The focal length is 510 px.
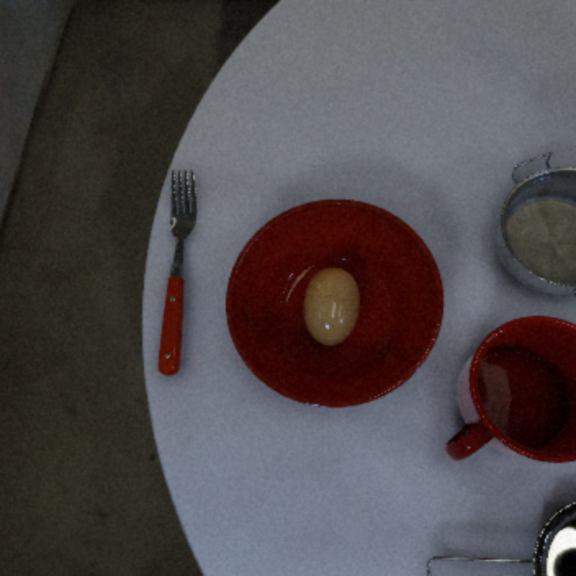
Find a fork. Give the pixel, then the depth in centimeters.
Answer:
(177,221), 48.5 centimeters

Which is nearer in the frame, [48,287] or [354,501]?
[354,501]

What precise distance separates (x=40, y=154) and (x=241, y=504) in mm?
1378

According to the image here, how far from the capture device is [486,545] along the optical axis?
370mm

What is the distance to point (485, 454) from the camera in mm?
389

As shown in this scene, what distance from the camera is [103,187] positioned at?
4.589 feet

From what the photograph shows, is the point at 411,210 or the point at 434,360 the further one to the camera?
the point at 411,210

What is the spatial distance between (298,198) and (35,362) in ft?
3.46

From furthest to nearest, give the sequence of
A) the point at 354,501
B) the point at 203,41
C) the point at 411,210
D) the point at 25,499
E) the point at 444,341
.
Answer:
the point at 203,41
the point at 25,499
the point at 411,210
the point at 444,341
the point at 354,501

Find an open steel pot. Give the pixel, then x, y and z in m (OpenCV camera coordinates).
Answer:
(575, 215), at (0.242, -0.061, 0.436)

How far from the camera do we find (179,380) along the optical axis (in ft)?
1.44

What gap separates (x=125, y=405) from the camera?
1201 mm

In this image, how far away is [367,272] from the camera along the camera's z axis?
0.44m

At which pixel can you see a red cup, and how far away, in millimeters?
(544, 408), 390 millimeters

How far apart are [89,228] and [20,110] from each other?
1.383 feet

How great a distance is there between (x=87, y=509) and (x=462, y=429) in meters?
1.03

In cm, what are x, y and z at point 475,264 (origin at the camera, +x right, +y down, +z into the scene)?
(15.8, -2.0, 43.6)

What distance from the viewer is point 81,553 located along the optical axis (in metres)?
1.11

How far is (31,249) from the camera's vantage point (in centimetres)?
137.1

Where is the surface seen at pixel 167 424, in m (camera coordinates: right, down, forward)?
(-0.102, 0.116, 0.430)
